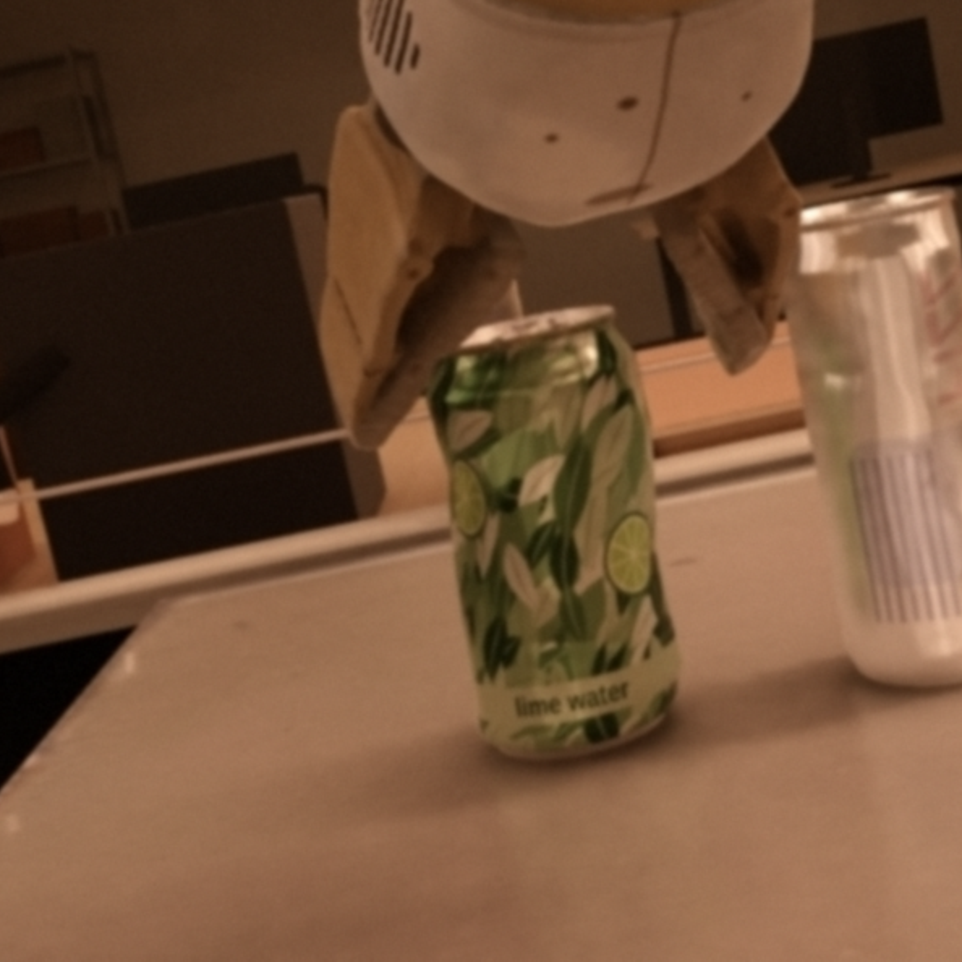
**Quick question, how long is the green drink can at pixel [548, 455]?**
12.4 centimeters

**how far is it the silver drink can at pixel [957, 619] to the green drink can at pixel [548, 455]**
12.4 centimeters

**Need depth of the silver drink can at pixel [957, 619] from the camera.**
47.3 centimeters

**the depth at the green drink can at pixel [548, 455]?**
46.0 centimeters

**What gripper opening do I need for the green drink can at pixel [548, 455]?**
5.9 centimeters

